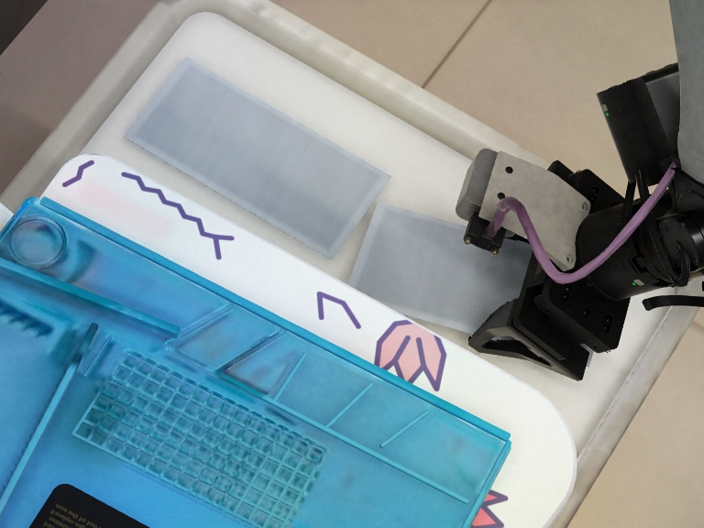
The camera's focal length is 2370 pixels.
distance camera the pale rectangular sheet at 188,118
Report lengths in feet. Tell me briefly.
Close to 5.3 ft.

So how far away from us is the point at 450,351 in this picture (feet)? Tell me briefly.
Somewhere near 4.2 ft.

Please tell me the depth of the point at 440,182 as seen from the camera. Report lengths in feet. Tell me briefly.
5.3 ft from the camera.

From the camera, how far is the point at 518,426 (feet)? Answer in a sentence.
Its depth is about 4.2 ft.

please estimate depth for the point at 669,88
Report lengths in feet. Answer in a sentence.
It's about 4.5 ft away.

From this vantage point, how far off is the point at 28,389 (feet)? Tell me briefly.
4.1 ft, roughly.

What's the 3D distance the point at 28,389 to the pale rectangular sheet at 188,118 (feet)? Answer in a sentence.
They're about 1.3 ft apart.

